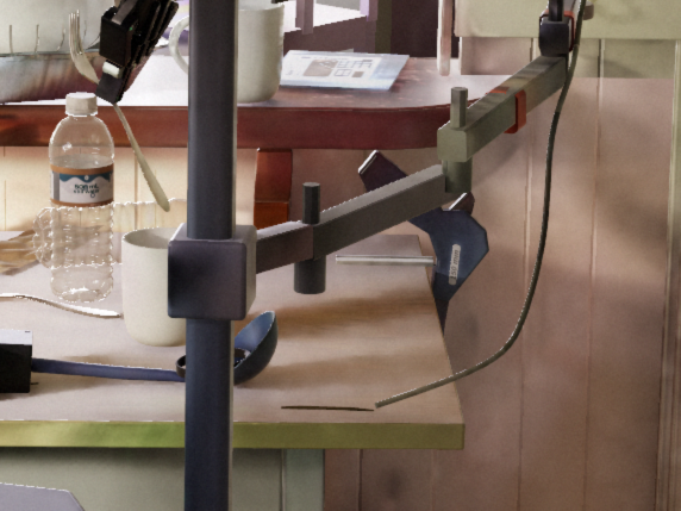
Check whether the width of the clear plastic bottle located at (74, 153) is under 0.3 feet. Yes or no?
Yes
